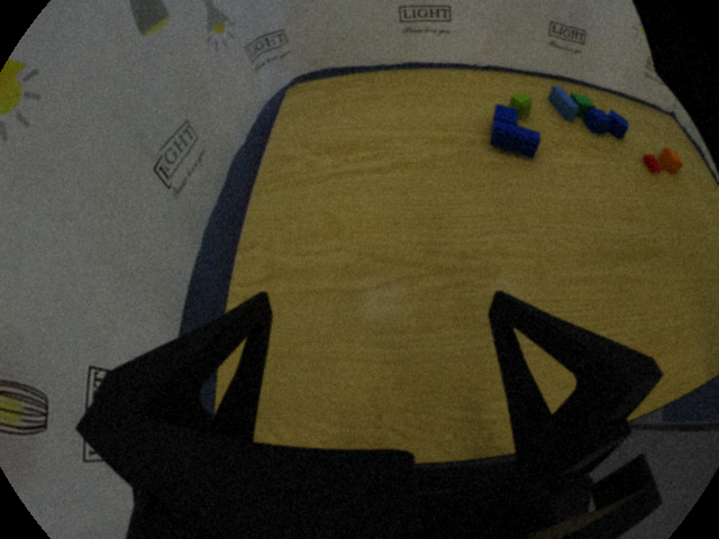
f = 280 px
Which is nearer to the camera, would you say: the surface at [321, 89] or the surface at [322, 284]?
Measured from the camera, the closer of the surface at [321, 89] and the surface at [322, 284] is the surface at [322, 284].
Which is nearer to the camera, would you say: the surface at [363, 418] or the blue toy brick located at [516, 139]?
Measured from the camera, the closer of the surface at [363, 418] and the blue toy brick located at [516, 139] is the surface at [363, 418].
Which is nearer to the camera, would you say: the light blue brick located at [565, 111] or the surface at [402, 301]?
Measured from the camera, the closer of the light blue brick located at [565, 111] and the surface at [402, 301] is the surface at [402, 301].
Which is nearer to the camera, would you say: the surface at [190, 12] or the surface at [94, 131]?
Measured from the camera, the closer of the surface at [190, 12] and the surface at [94, 131] is the surface at [94, 131].
Give me the range from the camera to the surface at [427, 432].
The scene depth at the surface at [427, 432] is 21.3 cm.
How far are the blue toy brick located at [516, 139] and the light blue brick located at [565, 111] from each other?
In the real scene, the blue toy brick located at [516, 139] and the light blue brick located at [565, 111] are separated by 17.1 cm, point to point.
